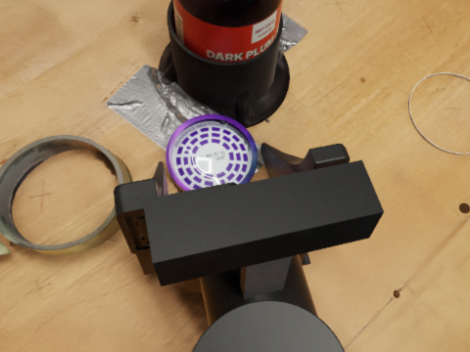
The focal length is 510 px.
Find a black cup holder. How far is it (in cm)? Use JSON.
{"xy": [169, 86], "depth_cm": 39.4}
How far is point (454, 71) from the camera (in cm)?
44.5
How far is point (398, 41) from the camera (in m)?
0.45
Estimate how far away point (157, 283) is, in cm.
34.0
